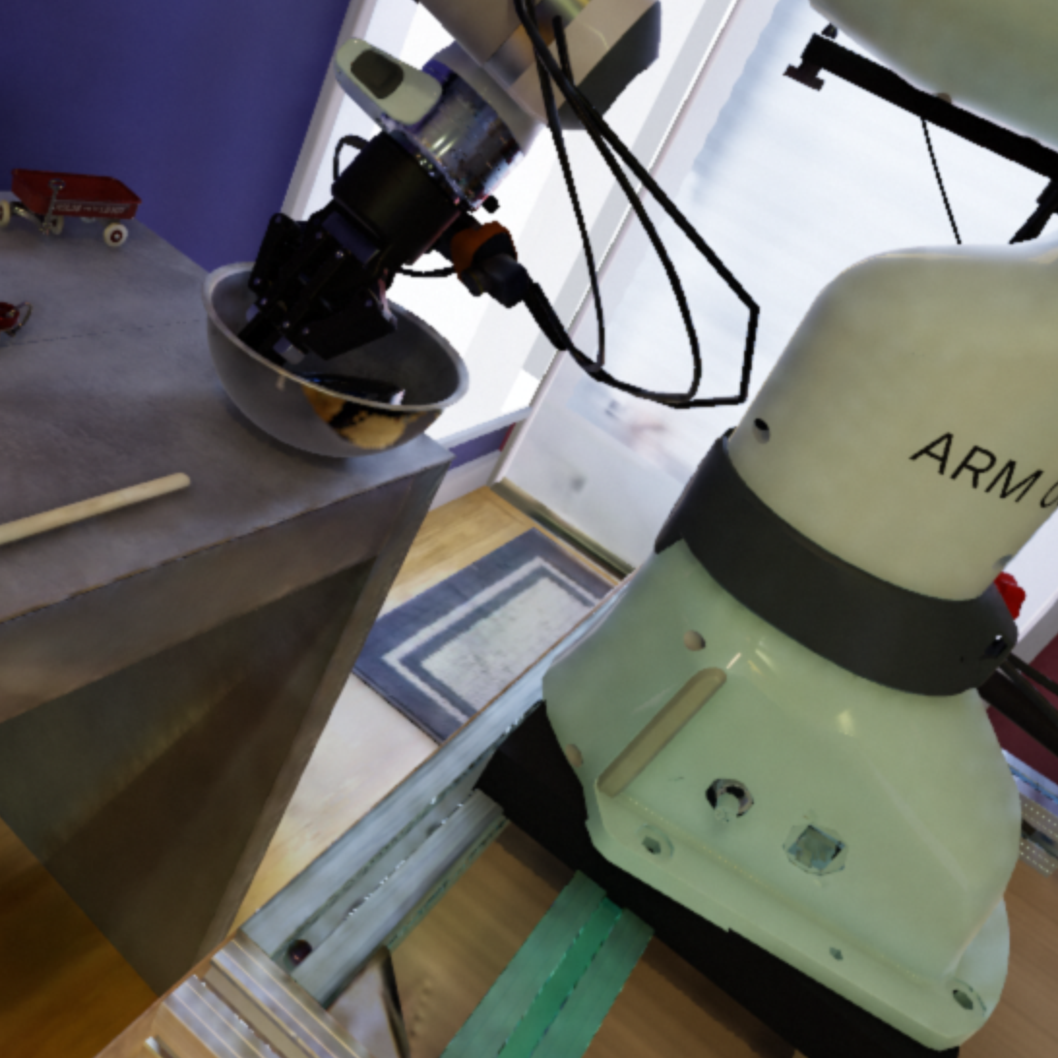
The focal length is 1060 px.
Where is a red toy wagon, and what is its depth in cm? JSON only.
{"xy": [37, 200], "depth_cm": 82.9}
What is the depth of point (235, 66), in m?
1.08
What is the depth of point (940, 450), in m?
0.35
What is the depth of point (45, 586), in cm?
54.5
